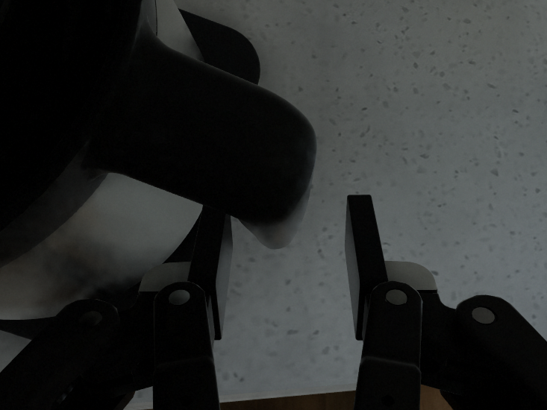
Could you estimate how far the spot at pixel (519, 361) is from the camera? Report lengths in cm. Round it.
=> 11 cm
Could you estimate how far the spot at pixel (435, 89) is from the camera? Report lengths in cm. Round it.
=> 34 cm
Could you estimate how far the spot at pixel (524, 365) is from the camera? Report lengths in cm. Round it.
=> 11 cm
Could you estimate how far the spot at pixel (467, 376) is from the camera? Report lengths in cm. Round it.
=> 13 cm
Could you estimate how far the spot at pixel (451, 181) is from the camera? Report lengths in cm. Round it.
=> 33 cm
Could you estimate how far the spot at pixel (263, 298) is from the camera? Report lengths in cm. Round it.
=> 32 cm
